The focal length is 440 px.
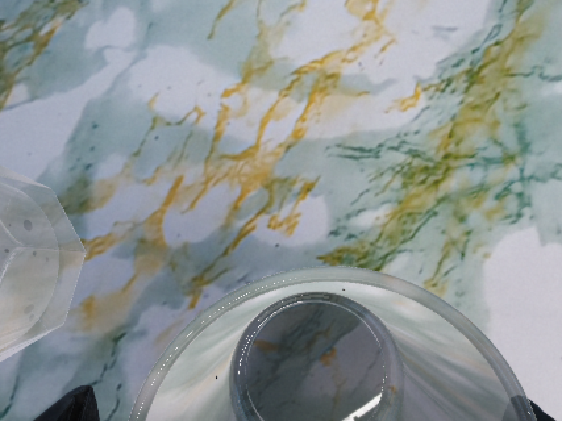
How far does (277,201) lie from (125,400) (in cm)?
8.6

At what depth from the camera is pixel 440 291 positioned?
0.154 m

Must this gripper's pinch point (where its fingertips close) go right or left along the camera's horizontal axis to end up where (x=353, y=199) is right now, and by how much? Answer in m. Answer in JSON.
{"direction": "right", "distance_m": 0.022}

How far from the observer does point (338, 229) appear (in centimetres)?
15.8

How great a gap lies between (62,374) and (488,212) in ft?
0.525

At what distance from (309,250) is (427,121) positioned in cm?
6.4

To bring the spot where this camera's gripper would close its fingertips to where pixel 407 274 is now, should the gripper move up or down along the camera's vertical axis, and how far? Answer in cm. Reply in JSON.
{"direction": "up", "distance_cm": 2.3}

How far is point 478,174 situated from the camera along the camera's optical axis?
158 mm

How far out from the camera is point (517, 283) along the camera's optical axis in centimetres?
15.4

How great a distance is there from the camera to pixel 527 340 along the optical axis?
0.151 metres

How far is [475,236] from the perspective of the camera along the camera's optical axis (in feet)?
0.512

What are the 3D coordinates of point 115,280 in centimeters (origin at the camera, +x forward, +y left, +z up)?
(15.9, 5.8, -2.5)

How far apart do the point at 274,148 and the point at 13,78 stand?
0.100 m

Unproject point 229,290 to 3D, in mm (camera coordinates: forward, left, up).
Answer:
(157, 18, -28)

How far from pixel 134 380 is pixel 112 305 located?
0.088 ft

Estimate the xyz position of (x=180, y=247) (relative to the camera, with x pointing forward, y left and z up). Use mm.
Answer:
(160, 36, -13)

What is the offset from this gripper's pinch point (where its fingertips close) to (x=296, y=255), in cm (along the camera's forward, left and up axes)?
(6.0, -0.1, 2.9)

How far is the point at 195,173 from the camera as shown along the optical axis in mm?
162

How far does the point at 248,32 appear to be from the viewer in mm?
167

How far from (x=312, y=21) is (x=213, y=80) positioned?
0.043m

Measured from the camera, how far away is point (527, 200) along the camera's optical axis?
0.157 metres

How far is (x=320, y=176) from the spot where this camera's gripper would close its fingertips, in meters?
0.086
